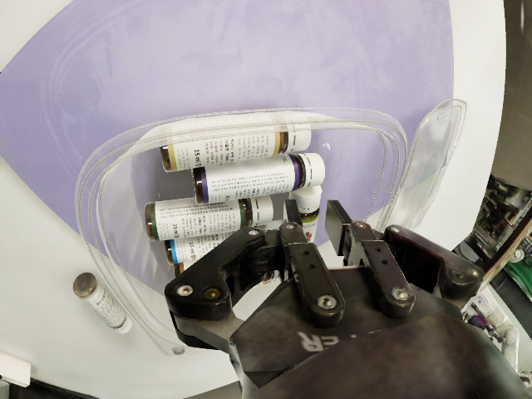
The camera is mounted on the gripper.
How far do I shift left or right to line up with the spot at pixel (x=140, y=369)?
(1) right: 239 mm (2) left: 239 mm
(2)
Please find the distance between the spot at pixel (x=360, y=77) and the gripper's fingertips.
(1) 60 mm (2) 97 mm
(2)
Distance from the jaw tips to the spot at pixel (x=490, y=122) along the approach axis?
(1) 100 mm (2) 369 mm (3) 192 mm (4) 710 mm
(1)
side-to-side offset of the spot at pixel (x=490, y=122) from fingertips
(1) left: 271 mm (2) right: 271 mm
(2)
What's the along-axis gap between the gripper tips and the spot at pixel (x=140, y=369)?
(1) 84 mm (2) 39 mm
(2)
